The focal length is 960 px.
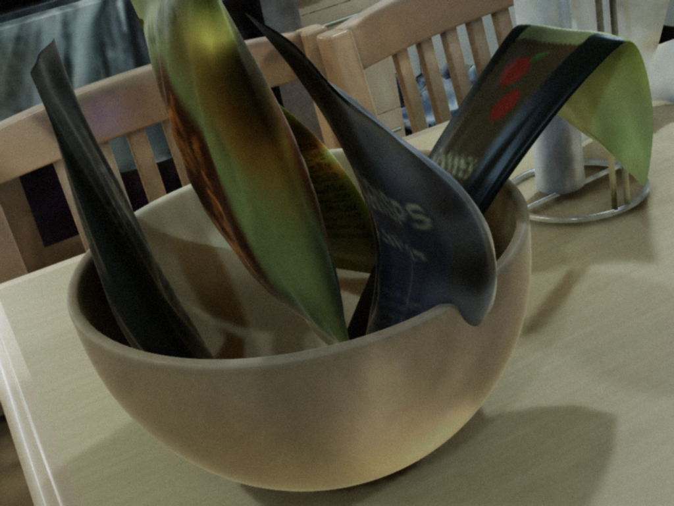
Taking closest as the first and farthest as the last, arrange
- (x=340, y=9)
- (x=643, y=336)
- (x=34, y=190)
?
1. (x=643, y=336)
2. (x=34, y=190)
3. (x=340, y=9)

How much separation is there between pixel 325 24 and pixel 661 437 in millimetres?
1734

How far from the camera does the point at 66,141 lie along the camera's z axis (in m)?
0.496

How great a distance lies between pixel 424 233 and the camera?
432 millimetres

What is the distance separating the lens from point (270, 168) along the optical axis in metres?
0.455

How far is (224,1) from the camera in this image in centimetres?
194.4

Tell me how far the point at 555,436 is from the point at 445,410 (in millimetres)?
104

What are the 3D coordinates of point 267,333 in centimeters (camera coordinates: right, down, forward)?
(-4.8, 5.6, 66.6)

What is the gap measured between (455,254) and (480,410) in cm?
18.9

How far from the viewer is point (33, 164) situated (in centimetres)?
103.8

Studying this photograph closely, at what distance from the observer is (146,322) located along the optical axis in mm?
520

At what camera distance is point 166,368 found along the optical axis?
1.476ft

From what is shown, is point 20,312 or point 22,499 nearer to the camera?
point 20,312

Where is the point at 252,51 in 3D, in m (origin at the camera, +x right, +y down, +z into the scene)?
(-0.100, -0.239, 1.136)

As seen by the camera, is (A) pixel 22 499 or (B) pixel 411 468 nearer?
(B) pixel 411 468

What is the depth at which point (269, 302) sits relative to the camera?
0.674 m

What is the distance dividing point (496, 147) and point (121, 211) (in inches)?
8.35
